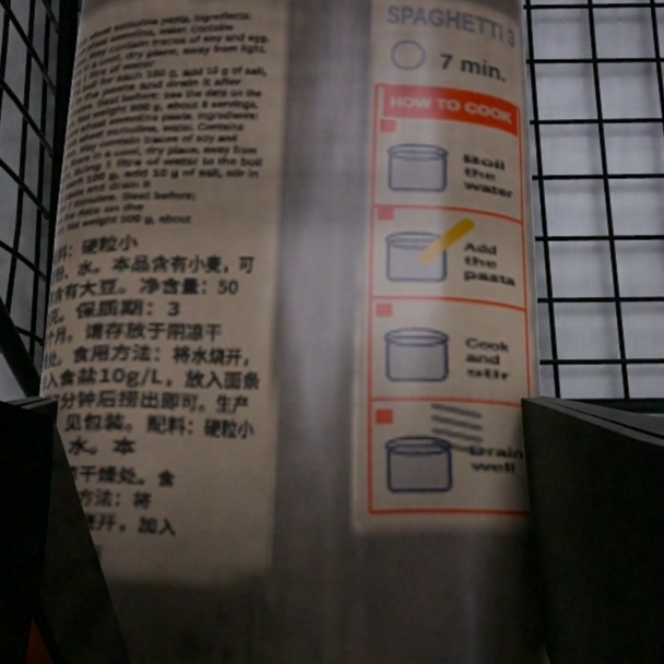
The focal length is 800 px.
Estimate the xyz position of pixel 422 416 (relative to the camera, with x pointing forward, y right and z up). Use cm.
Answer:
(11.4, 1.3, -1.2)

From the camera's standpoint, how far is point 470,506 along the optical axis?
11.2cm

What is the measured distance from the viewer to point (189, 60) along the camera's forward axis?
0.126 m

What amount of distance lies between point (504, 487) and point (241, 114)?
0.068 metres

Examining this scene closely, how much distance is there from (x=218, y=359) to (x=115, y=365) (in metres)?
0.015

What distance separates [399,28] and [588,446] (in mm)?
73

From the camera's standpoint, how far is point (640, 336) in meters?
0.160

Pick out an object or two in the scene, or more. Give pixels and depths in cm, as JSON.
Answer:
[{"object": "black wire basket", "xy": [32, 379], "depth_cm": 14.2}]

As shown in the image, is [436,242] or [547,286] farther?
[547,286]

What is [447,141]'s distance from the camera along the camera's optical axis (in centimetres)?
12.4

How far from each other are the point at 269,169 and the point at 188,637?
6.7 centimetres

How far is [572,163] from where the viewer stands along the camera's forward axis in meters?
0.166

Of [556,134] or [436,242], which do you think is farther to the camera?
[556,134]

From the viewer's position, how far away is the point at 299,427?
4.42 inches

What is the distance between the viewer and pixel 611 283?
0.532 ft

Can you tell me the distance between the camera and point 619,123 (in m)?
0.168

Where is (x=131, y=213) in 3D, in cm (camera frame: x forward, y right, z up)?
(12.2, -3.0, 1.8)
